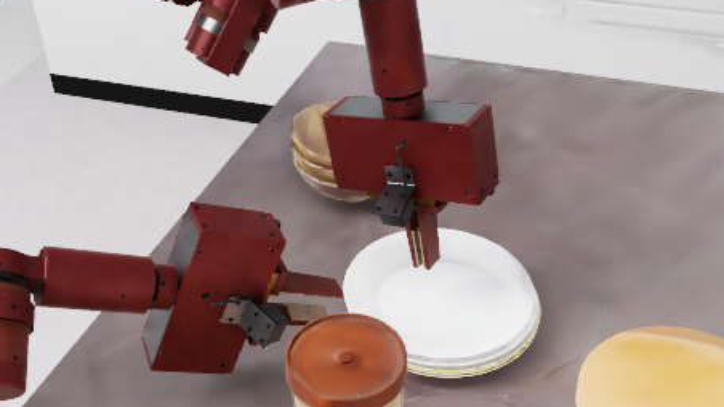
Query: How far off is pixel (313, 135) from whoever took this picture?
[A] 41.4 inches
[B] 22.8 inches
Result: A
Query: Is the separation between the white plate at pixel (474, 359) and the camera under 60 inches?
[A] Yes
[B] No
Result: A
Query: What's the depth of pixel (183, 354) in this frame?
[A] 29.8 inches
[B] 16.8 inches
Result: A
Query: Compute the depth of pixel (694, 385) in camera coordinates.
[A] 26.4 inches
[B] 17.7 inches
Result: B
Query: Let me know the depth of pixel (277, 268).
[A] 21.3 inches
[B] 15.2 inches
[C] 29.8 inches
[D] 10.8 inches
Result: C
Query: Quick check: how far is the white plate at pixel (474, 359) from pixel (277, 268)?
[A] 25.0 inches
[B] 7.5 inches
[C] 4.1 inches
[D] 13.7 inches
Result: B
Query: Need depth of pixel (340, 148) from the camera.
[A] 31.9 inches
[B] 66.7 inches
Result: A
Query: How far does the camera sit from pixel (364, 15)?
[A] 28.8 inches
[B] 16.5 inches
[C] 87.9 inches
[D] 50.3 inches
Result: A
